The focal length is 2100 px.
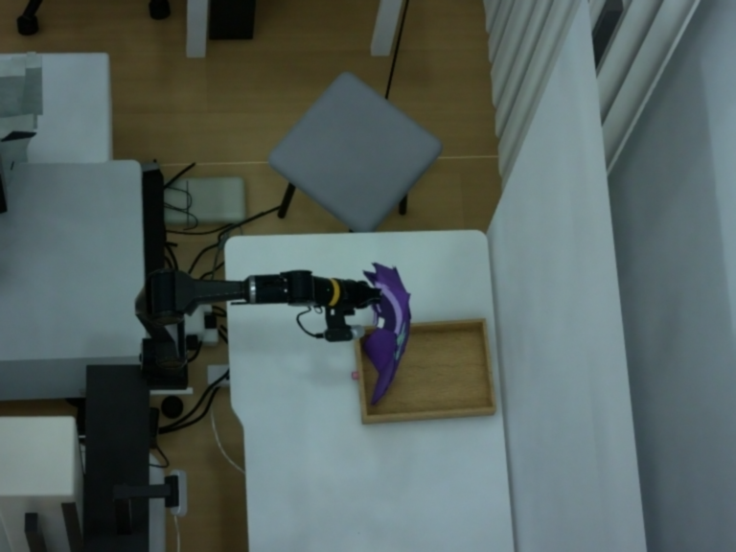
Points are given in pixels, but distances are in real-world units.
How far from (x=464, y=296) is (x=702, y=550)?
99.9cm

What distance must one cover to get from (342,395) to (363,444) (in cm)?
11.8

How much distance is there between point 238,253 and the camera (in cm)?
468.6

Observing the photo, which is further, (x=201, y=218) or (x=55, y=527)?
(x=201, y=218)

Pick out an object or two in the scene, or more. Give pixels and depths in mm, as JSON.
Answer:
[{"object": "stool", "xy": [334, 142], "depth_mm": 5124}, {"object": "chair", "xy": [27, 20], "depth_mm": 5572}]

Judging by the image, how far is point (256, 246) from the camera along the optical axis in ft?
15.405

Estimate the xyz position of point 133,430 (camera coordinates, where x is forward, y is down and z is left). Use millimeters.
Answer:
(4377, 322, 487)

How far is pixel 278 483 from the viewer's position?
4520 millimetres

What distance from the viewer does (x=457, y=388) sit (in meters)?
4.623

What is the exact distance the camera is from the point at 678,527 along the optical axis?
161.10 inches

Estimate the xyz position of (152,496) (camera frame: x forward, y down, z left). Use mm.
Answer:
(4017, 422, 411)

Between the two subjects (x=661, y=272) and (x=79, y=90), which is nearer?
(x=661, y=272)

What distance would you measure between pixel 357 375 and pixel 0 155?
964 mm

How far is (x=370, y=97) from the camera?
5.173 meters

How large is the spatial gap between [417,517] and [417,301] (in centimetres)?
49.2

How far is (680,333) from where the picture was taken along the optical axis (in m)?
4.049

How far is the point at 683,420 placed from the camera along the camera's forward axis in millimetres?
4039

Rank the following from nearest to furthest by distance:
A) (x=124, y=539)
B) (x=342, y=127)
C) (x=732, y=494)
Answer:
(x=732, y=494)
(x=124, y=539)
(x=342, y=127)
